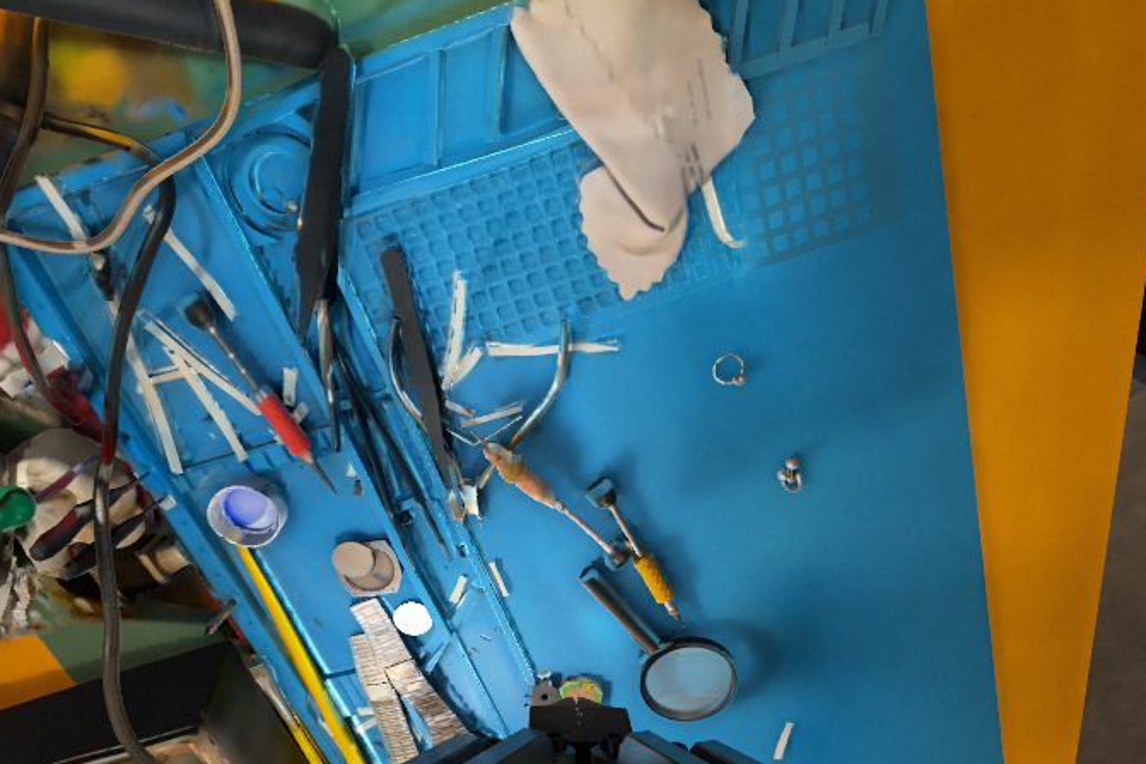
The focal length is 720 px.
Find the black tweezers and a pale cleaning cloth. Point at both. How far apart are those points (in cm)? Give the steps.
Black tweezers: pixel (330, 110), depth ≈ 25.1 cm
Pale cleaning cloth: pixel (636, 99), depth ≈ 25.3 cm
Offset across the image ≈ 10.7 cm
Depth offset = 25.3 - 25.1 = 0.2 cm
Total distance = sqrt(offset across the image^2 + depth offset^2) = sqrt(10.7^2 + 0.2^2) = 10.7 cm
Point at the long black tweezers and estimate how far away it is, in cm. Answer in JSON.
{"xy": [356, 399], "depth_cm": 29.9}
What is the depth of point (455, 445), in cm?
32.2
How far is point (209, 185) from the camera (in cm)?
26.7
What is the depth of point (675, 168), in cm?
26.8
